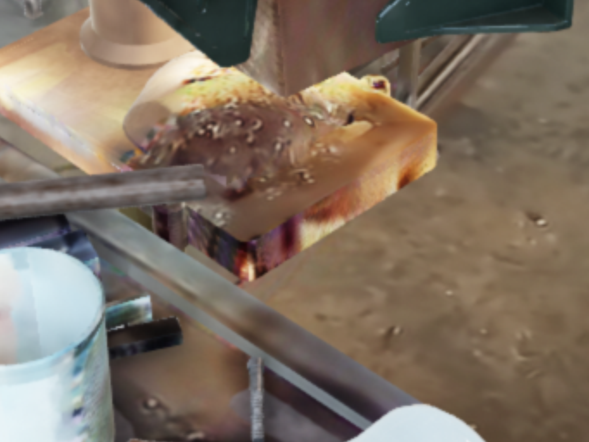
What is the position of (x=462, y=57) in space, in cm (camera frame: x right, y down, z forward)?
(26.1, -25.5, 255.6)

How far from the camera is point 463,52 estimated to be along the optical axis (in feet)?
8.38

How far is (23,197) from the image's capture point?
0.76m

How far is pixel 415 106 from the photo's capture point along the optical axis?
237.1cm

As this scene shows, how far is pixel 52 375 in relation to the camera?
611 mm

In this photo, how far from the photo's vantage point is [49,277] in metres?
0.66

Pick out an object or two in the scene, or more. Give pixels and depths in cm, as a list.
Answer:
- cup (21, 429): 62.3 cm

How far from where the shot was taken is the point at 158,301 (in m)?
0.76

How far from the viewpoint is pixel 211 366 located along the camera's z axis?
28.43 inches

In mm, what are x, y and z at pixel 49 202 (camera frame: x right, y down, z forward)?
(-115, -8, 758)

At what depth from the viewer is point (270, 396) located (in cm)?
70.7
